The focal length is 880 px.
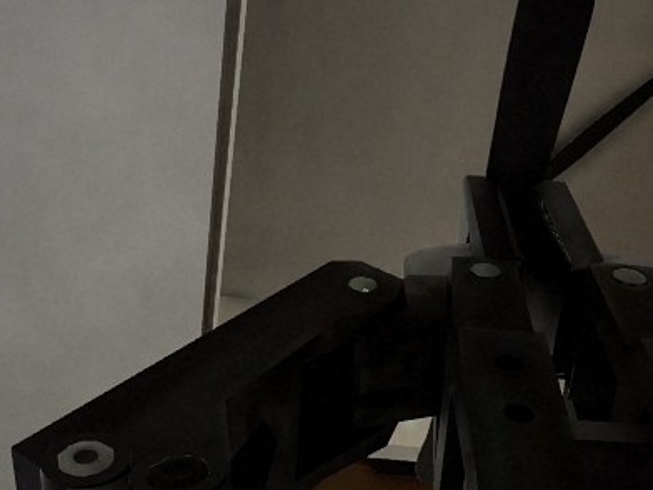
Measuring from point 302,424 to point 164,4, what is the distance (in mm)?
105

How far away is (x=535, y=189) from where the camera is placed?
16.2cm

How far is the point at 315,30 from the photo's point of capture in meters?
0.37

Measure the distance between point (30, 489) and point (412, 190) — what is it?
345 millimetres

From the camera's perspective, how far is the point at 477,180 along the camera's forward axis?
16.6 centimetres

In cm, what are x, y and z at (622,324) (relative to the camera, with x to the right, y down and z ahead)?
(4.0, 1.1, 11.6)

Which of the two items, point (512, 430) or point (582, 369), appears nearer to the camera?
point (512, 430)

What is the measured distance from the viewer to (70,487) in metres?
0.09

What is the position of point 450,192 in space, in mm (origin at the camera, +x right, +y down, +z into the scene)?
(61, -26, 426)

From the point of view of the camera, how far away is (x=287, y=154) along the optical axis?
413 mm

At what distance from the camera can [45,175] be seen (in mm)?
224

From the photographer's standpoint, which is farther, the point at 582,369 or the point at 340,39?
the point at 340,39

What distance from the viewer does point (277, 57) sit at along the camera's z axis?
379mm

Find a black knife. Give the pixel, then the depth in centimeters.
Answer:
[520, 127], 15.8 centimeters

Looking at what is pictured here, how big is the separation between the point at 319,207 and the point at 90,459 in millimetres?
347

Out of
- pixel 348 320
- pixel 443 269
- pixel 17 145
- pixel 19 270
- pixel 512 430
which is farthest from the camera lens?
pixel 19 270

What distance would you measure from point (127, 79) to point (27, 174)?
0.132 feet

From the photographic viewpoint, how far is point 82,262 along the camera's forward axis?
0.801 ft
